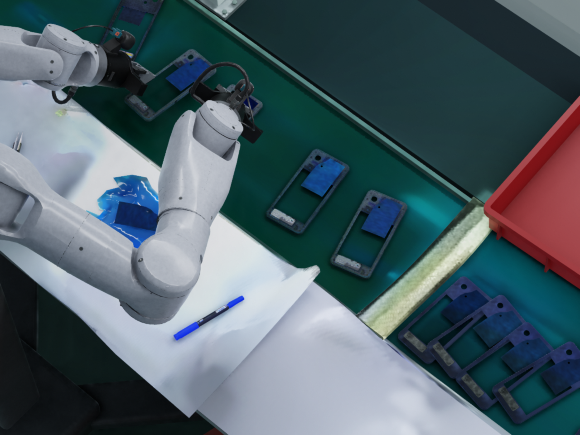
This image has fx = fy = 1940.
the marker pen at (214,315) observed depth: 331 cm.
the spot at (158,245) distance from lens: 289 cm.
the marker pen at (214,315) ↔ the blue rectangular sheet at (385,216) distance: 36 cm.
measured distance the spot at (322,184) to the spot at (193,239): 56 cm.
